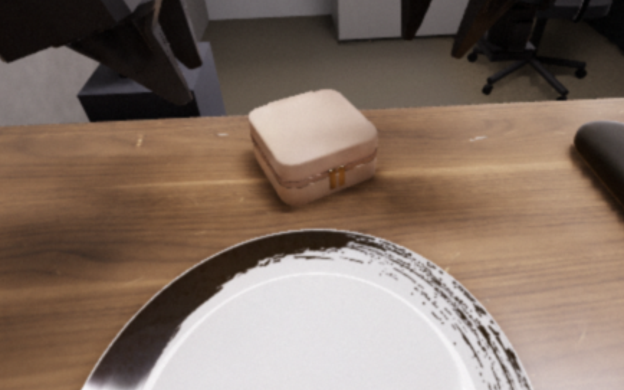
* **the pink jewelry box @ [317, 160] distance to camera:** 34.0 cm
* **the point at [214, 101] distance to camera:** 63.6 cm
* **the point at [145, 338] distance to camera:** 27.9 cm
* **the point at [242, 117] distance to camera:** 47.1 cm
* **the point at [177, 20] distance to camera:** 28.6 cm
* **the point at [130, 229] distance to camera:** 36.1 cm
